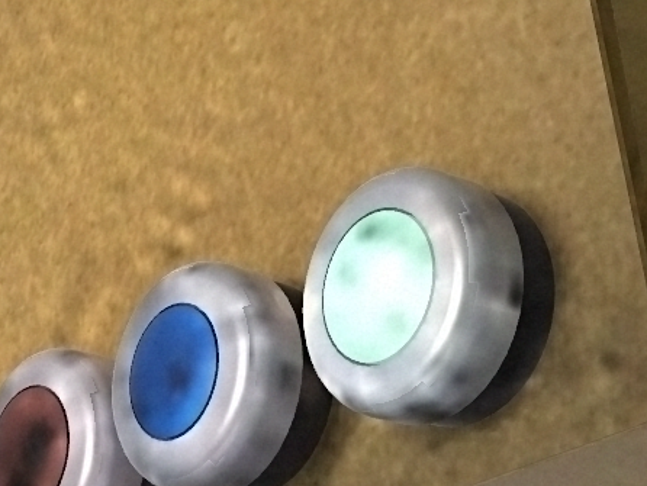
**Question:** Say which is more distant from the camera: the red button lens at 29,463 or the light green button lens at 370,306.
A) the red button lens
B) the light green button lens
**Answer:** A)

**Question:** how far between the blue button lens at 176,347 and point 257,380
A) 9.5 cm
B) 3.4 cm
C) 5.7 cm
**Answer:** B)

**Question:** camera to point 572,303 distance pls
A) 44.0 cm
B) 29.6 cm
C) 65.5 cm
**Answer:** C)

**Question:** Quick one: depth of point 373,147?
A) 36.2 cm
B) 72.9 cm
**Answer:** B)

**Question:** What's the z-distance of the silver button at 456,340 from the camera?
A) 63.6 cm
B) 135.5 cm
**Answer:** A)

